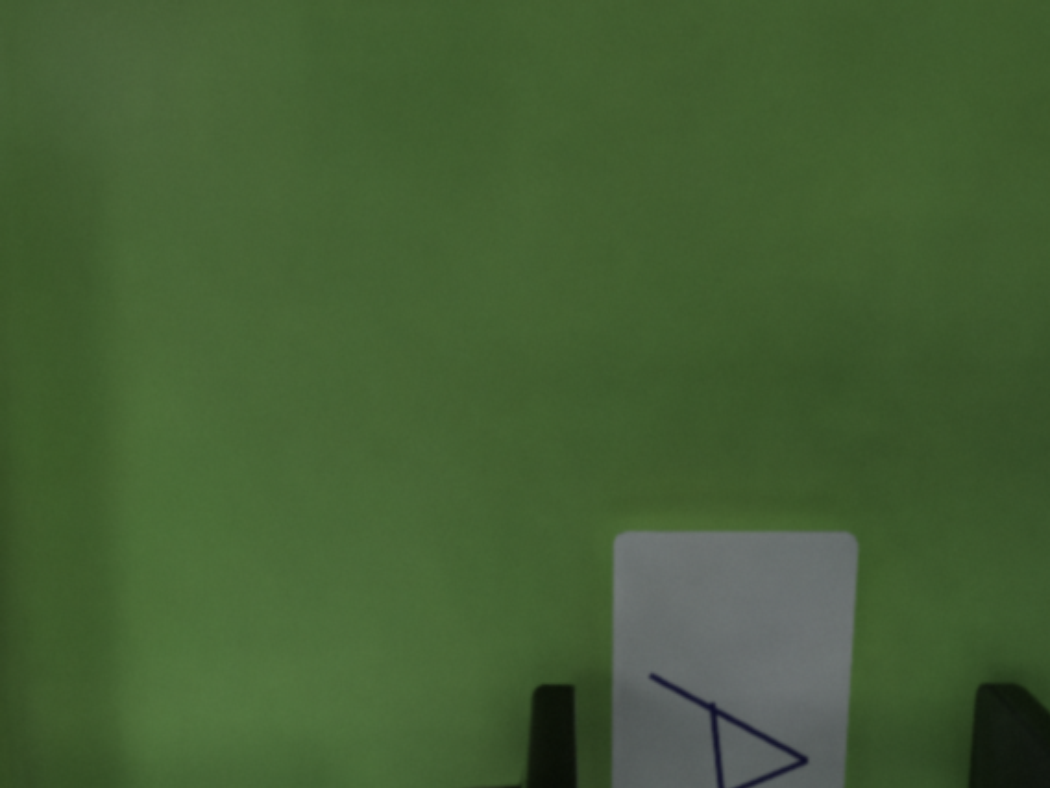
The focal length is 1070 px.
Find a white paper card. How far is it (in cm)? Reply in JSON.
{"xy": [699, 770], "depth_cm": 16.8}
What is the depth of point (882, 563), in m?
0.16
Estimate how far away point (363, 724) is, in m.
0.17
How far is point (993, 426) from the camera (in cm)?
16.0
